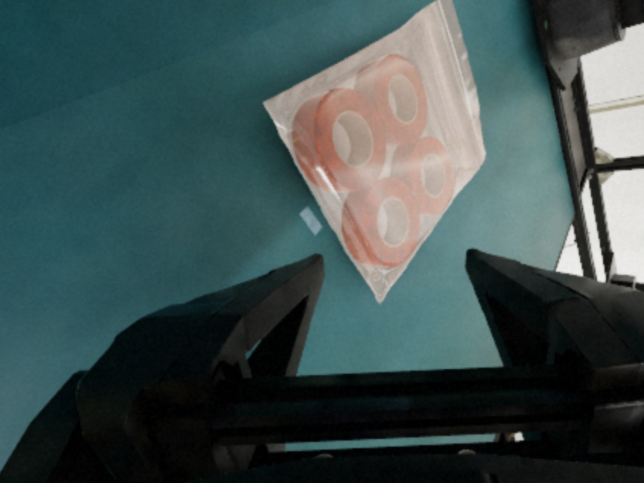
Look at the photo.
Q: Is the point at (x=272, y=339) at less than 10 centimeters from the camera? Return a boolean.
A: False
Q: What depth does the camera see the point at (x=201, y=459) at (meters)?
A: 0.094 meters
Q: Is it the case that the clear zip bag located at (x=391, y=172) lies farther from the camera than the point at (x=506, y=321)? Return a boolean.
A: True
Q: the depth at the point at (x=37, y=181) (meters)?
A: 0.157 meters
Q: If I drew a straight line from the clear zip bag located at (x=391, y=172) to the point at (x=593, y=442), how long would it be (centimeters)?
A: 19.4 centimeters
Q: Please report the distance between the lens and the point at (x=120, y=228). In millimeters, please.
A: 173 millimeters
